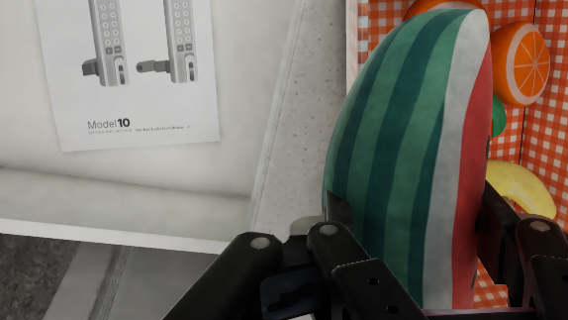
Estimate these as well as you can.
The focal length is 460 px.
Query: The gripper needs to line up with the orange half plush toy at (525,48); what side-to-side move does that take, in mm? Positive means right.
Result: +101
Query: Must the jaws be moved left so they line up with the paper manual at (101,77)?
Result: Yes
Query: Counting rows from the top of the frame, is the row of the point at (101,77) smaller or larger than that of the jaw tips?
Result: Smaller
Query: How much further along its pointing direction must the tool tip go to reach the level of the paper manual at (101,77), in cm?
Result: 27.1
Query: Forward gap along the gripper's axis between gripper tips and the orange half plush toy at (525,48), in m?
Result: 0.130
